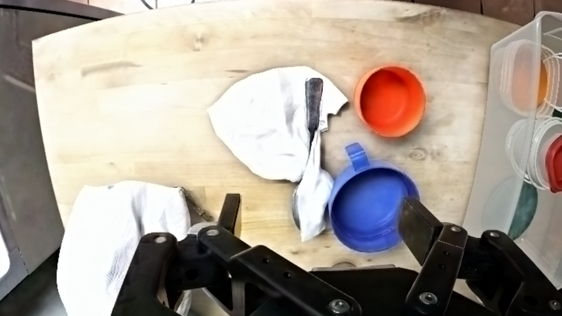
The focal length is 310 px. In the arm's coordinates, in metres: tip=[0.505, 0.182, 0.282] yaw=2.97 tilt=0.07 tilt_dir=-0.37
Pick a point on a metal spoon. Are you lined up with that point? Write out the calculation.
Metal spoon: at (313, 120)
Going straight down, the gripper lands at: (303, 132)
Gap right in the picture ≈ 0.011 m
Gap up in the picture ≈ 0.015 m
Picture right, in the arm's axes = (cos(yaw), sin(yaw)) = (cos(2.97), sin(2.97)) = (-0.985, 0.171)
Picture up, in the arm's axes = (-sin(yaw), cos(yaw)) = (-0.171, -0.985)
Move = gap right * picture right + gap up * picture up = 0.011 * (-0.985, 0.171) + 0.015 * (-0.171, -0.985) = (-0.013, -0.013) m
New position = tip + move = (0.505, 0.182) + (-0.013, -0.013) = (0.492, 0.169) m
Length of the move = sqrt((-0.013)^2 + (-0.013)^2) = 0.018 m
Lined up (within 0.02 m)? 0.018 < 0.02, so yes
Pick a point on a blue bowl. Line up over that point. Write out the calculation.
Blue bowl: at (377, 211)
Going straight down, the gripper lands at: (303, 132)
Gap right in the picture ≈ 0.101 m
Gap up in the picture ≈ -0.096 m
Picture right, in the arm's axes = (cos(yaw), sin(yaw)) = (cos(2.97), sin(2.97)) = (-0.985, 0.171)
Picture up, in the arm's axes = (-sin(yaw), cos(yaw)) = (-0.171, -0.985)
Move = gap right * picture right + gap up * picture up = 0.101 * (-0.985, 0.171) + (-0.096) * (-0.171, -0.985) = (-0.083, 0.112) m
New position = tip + move = (0.505, 0.182) + (-0.083, 0.112) = (0.422, 0.294) m
Length of the move = sqrt((-0.083)^2 + 0.112^2) = 0.139 m
Lined up already (within 0.02 m)? 0.139 >= 0.02, so no
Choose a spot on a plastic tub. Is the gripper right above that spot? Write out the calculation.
Plastic tub: at (545, 108)
Going straight down, the gripper lands at: (303, 132)
Gap right in the picture ≈ 0.314 m
Gap up in the picture ≈ 0.064 m
Picture right, in the arm's axes = (cos(yaw), sin(yaw)) = (cos(2.97), sin(2.97)) = (-0.985, 0.171)
Picture up, in the arm's axes = (-sin(yaw), cos(yaw)) = (-0.171, -0.985)
Move = gap right * picture right + gap up * picture up = 0.314 * (-0.985, 0.171) + 0.064 * (-0.171, -0.985) = (-0.320, -0.009) m
New position = tip + move = (0.505, 0.182) + (-0.320, -0.009) = (0.185, 0.173) m
Length of the move = sqrt((-0.320)^2 + (-0.009)^2) = 0.320 m
Lined up (within 0.02 m)? 0.320 >= 0.02, so no
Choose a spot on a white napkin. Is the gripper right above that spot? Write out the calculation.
White napkin: at (275, 104)
Going straight down, the gripper lands at: (303, 132)
Gap right in the picture ≈ -0.033 m
Gap up in the picture ≈ 0.033 m
Picture right, in the arm's axes = (cos(yaw), sin(yaw)) = (cos(2.97), sin(2.97)) = (-0.985, 0.171)
Picture up, in the arm's axes = (-sin(yaw), cos(yaw)) = (-0.171, -0.985)
Move = gap right * picture right + gap up * picture up = -0.033 * (-0.985, 0.171) + 0.033 * (-0.171, -0.985) = (0.027, -0.038) m
New position = tip + move = (0.505, 0.182) + (0.027, -0.038) = (0.532, 0.144) m
Length of the move = sqrt(0.027^2 + (-0.038)^2) = 0.047 m
Lined up (within 0.02 m)? 0.047 >= 0.02, so no
